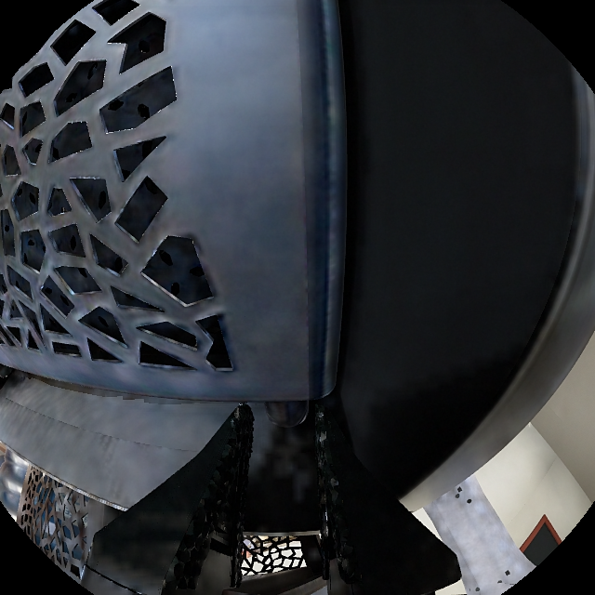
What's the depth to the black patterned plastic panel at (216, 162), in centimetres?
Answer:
approximately 4.6 centimetres
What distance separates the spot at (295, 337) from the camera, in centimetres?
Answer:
approximately 7.0 centimetres
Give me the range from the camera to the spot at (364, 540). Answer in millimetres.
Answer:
approximately 31 millimetres
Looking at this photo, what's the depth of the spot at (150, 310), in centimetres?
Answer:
approximately 6.4 centimetres
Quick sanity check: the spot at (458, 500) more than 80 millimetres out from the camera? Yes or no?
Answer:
yes
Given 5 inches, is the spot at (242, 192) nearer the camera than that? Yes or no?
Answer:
yes
